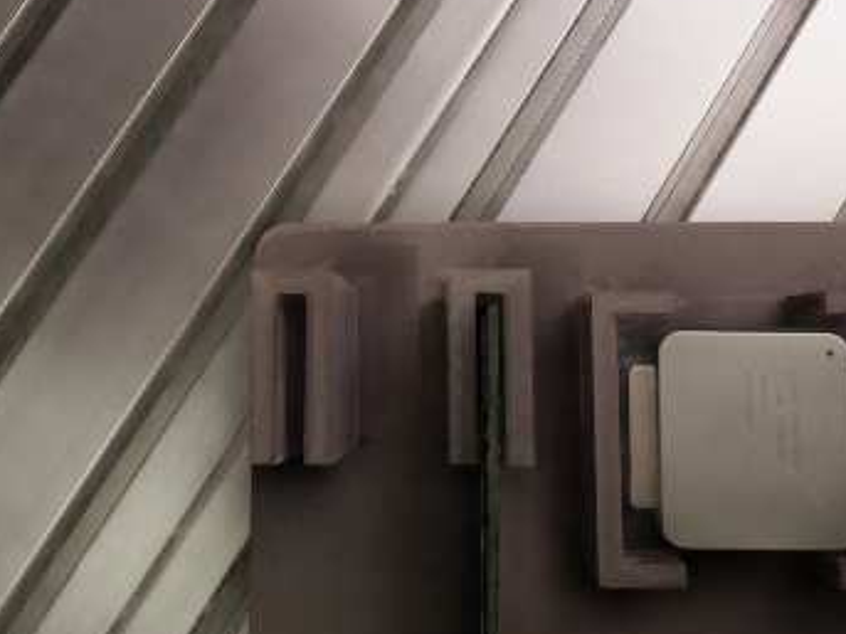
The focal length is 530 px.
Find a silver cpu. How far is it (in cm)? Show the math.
Position in the image: (802, 460)
Edge pixels: (749, 328), (749, 550)
Apparent size = 550 - 328 = 222 px
True size ≈ 4.3 cm
Depth = focal length × true size / apparent size = 530 × 4.3 / 222 = 10.3 cm
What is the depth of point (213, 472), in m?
0.13
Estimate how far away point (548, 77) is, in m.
0.14
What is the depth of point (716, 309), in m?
0.12
